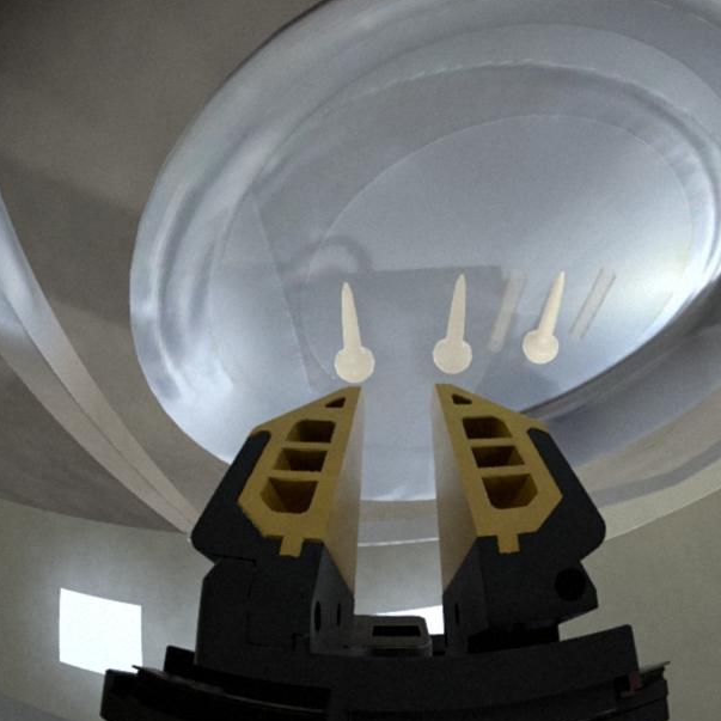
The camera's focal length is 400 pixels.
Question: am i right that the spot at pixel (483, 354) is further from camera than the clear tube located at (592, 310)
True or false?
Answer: true

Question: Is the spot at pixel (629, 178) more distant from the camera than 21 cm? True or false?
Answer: false

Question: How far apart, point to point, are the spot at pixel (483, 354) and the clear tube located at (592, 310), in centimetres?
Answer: Somewhere around 5.3 cm.

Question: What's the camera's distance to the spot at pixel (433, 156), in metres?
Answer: That's 0.094 m.

